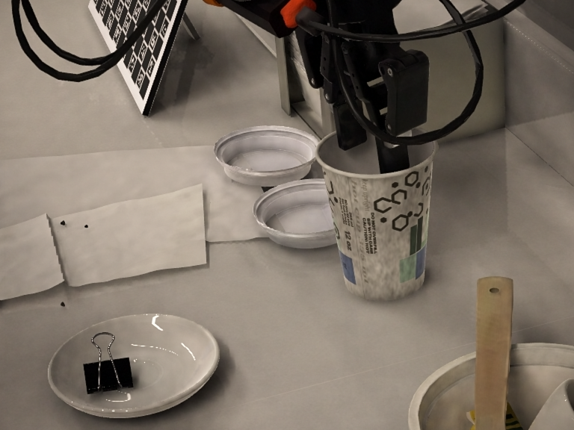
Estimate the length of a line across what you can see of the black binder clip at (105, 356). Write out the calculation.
Real size ≈ 4.2 cm
Opposite edges: (102, 332), (110, 391)
Apparent size = √((110 − 102)² + (391 − 332)²) = 60 px
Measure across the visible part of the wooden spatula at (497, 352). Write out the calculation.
Real size ≈ 2.2 cm
Opposite edges: (476, 352), (510, 353)
Apparent size = √((510 − 476)² + (353 − 352)²) = 34 px
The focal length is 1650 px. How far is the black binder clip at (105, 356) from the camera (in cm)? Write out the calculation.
Depth = focal length × real size / apparent size = 1650 × 4.2 / 60 = 115.5 cm
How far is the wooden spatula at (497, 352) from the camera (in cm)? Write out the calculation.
Depth = focal length × real size / apparent size = 1650 × 2.2 / 34 = 106.8 cm
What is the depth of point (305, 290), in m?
1.259
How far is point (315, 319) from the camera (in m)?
1.221
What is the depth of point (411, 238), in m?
1.212
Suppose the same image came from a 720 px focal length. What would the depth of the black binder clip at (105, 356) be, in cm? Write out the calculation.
Depth = focal length × real size / apparent size = 720 × 4.2 / 60 = 50.4 cm
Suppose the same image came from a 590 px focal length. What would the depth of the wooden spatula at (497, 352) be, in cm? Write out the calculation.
Depth = focal length × real size / apparent size = 590 × 2.2 / 34 = 38.2 cm
